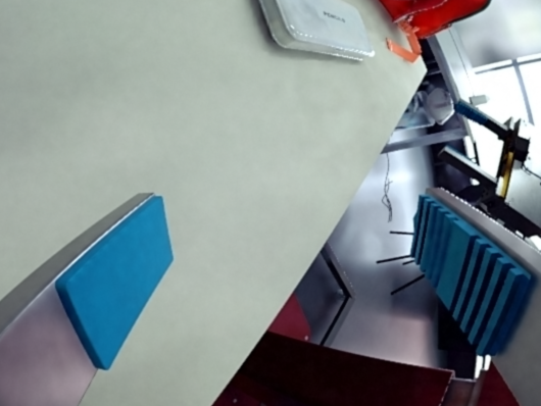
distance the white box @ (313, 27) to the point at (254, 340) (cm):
30.4
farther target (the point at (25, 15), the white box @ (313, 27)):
white box @ (313, 27)
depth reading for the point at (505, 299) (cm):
3.8
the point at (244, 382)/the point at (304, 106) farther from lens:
point at (244, 382)
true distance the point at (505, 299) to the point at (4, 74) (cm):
23.7
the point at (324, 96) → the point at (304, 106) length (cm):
4.2
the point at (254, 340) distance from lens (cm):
22.0
